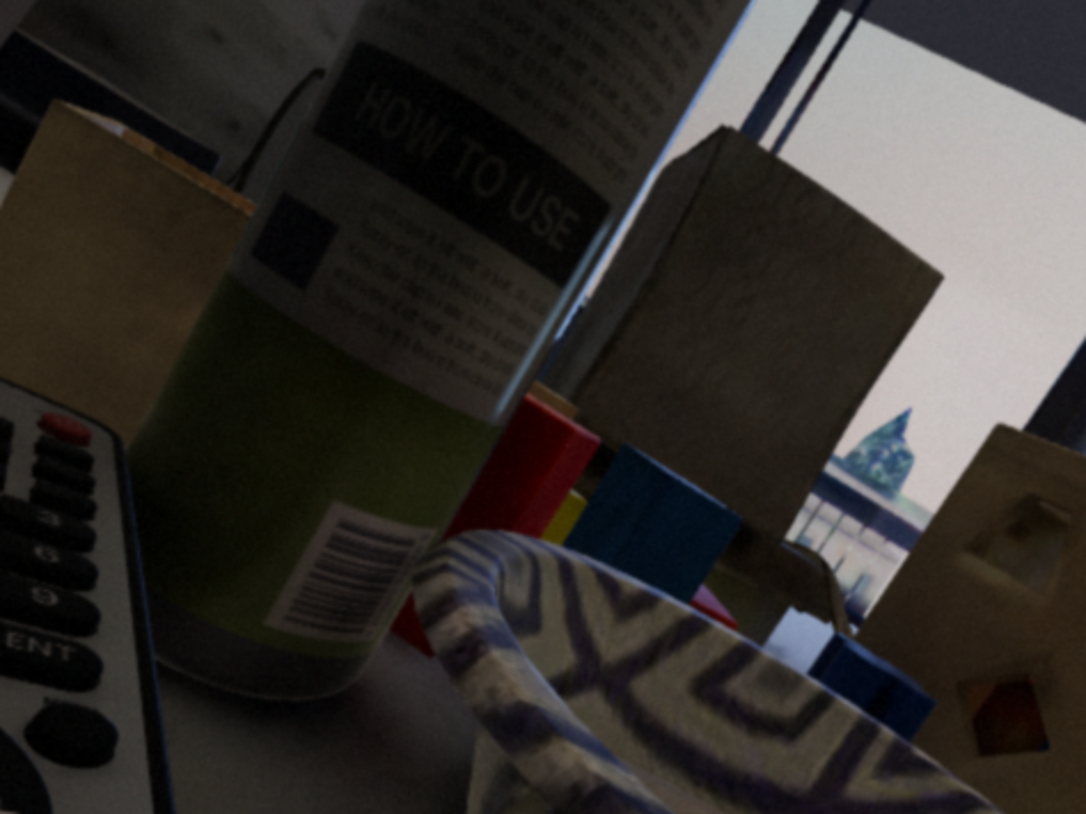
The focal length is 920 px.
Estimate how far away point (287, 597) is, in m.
0.134
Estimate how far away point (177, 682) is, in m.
0.136
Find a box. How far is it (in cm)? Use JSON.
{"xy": [713, 301], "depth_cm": 36.1}
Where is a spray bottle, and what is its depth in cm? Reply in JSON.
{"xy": [326, 455], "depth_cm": 12.9}
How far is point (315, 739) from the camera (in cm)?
14.3
